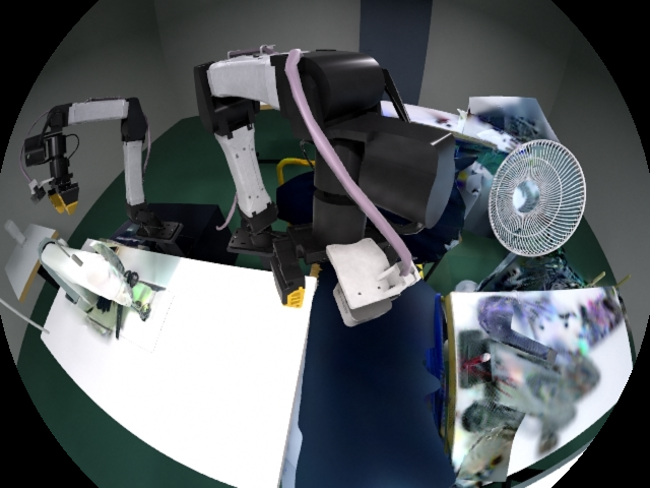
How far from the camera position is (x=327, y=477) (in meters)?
0.28

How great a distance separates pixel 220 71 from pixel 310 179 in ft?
2.14

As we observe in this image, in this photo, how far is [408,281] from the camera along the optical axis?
0.575 ft

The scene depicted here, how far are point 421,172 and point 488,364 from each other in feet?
1.83

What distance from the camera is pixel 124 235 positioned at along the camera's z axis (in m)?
0.90

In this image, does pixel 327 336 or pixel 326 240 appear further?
pixel 327 336

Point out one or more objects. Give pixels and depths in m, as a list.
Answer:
- white sewing machine [83, 265]: 0.269 m
- white pedestal fan [521, 203]: 0.552 m

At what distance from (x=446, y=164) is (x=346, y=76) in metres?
0.09

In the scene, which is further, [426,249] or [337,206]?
[426,249]

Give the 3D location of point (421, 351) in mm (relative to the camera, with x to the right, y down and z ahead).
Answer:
(237, 262, 484)

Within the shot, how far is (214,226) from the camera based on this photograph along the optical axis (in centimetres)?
116.5

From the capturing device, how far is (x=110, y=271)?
1.085ft

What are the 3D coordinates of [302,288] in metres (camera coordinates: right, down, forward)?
(-0.024, 0.046, 0.234)

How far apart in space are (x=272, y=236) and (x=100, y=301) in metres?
0.64

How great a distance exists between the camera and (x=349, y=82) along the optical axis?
0.13 metres

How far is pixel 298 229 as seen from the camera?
256 millimetres

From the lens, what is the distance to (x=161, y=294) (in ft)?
1.69

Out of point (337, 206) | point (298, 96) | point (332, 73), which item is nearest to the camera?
point (298, 96)
